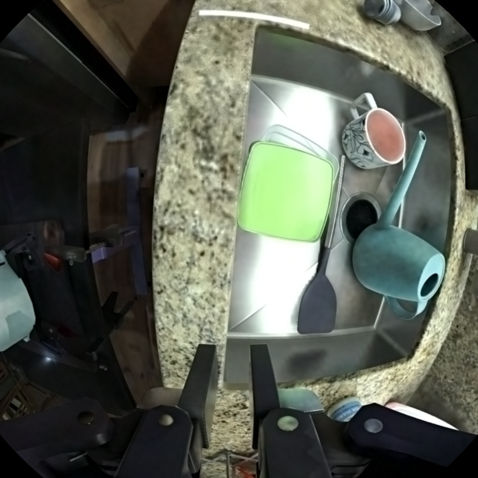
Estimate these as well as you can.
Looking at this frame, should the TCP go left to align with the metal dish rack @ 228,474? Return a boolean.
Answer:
True
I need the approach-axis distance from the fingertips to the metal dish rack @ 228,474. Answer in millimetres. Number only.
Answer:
141
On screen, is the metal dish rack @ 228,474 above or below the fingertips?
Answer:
Below
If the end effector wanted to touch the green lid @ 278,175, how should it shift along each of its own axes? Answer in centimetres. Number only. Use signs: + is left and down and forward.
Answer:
-4.8, -11.8, 15.7
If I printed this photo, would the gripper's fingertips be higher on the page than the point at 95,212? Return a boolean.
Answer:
False
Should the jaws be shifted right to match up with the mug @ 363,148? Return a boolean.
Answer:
True
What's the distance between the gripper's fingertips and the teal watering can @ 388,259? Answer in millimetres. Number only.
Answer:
332
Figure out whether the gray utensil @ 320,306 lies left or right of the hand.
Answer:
right
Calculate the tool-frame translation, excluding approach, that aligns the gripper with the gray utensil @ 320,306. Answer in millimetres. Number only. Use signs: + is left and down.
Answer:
-167, 97
